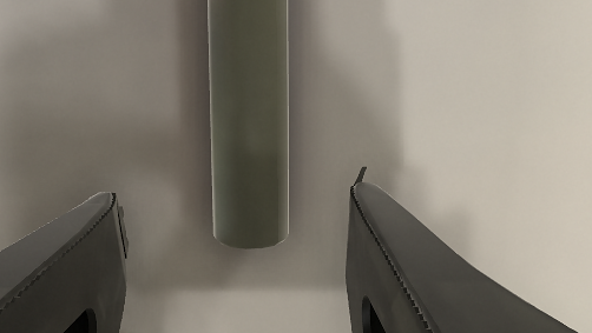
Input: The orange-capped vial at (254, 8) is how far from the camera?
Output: Around 3.8 in.
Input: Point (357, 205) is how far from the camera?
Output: Around 3.2 in.
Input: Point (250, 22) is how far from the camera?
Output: Around 3.8 in.
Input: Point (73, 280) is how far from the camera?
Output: Around 2.7 in.
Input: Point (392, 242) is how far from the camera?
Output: Around 2.6 in.
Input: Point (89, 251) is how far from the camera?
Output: Around 2.9 in.
